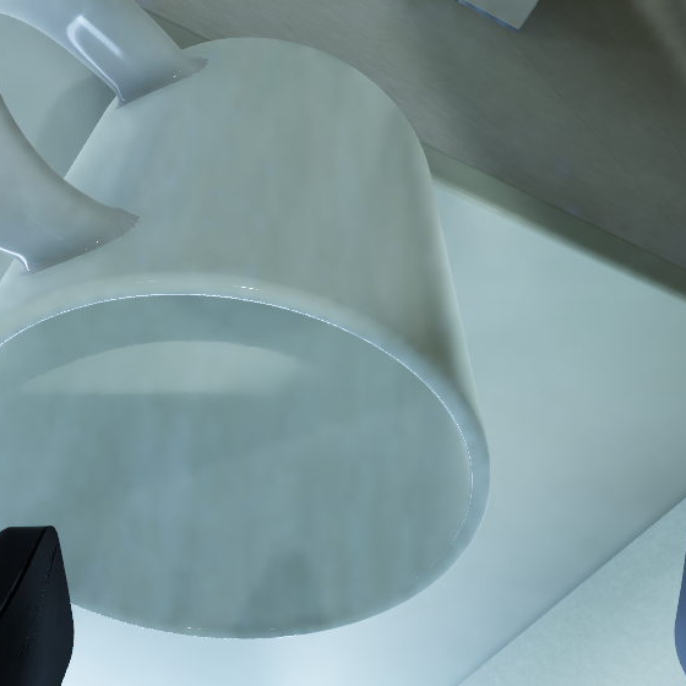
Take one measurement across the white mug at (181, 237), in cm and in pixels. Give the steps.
Real size: about 12.1 cm
Opposite edges: (154, 19), (233, 639)
Apparent size = sqrt((233 - 154)^2 + (639 - 19)^2) = 625 px
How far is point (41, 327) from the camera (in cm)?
18.7
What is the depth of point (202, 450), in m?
0.214
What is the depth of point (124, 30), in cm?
16.8
